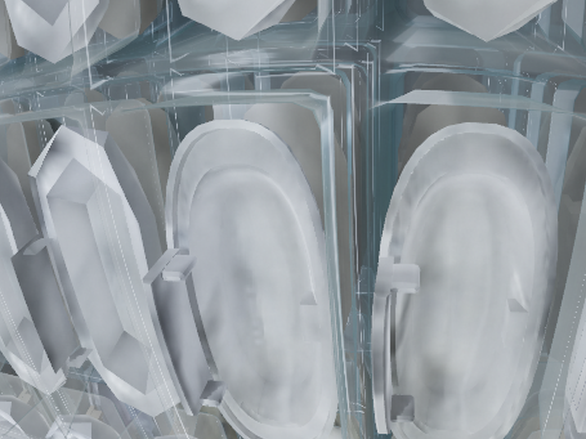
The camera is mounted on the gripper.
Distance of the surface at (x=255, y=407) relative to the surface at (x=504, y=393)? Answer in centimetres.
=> Around 4.5 cm
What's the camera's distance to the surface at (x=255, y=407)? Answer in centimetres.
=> Around 8.7 cm
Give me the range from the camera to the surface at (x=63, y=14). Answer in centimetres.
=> Around 6.6 cm
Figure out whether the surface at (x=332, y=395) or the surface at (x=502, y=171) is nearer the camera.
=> The surface at (x=502, y=171)
